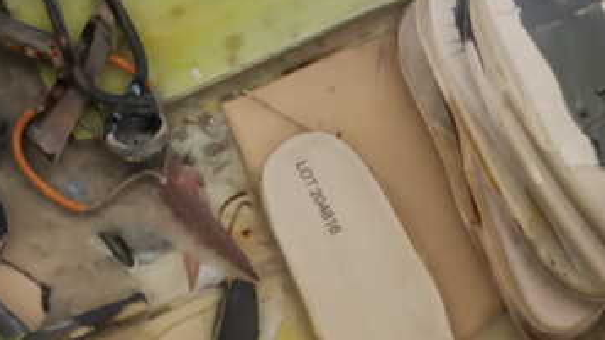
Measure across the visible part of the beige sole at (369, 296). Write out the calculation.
Actual span ~ 9.2 cm
Edges: (310, 321), (430, 272)
Apparent span = sqrt((430 - 310)**2 + (321 - 272)**2) = 130 px
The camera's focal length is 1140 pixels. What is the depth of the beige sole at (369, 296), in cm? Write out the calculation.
Depth = focal length * actual span / apparent span = 1140 * 9.2 / 130 = 80.7 cm
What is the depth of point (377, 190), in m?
0.813
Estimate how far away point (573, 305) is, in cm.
75.5
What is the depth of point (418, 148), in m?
0.846
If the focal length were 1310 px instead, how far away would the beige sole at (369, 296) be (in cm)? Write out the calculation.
Depth = focal length * actual span / apparent span = 1310 * 9.2 / 130 = 92.7 cm
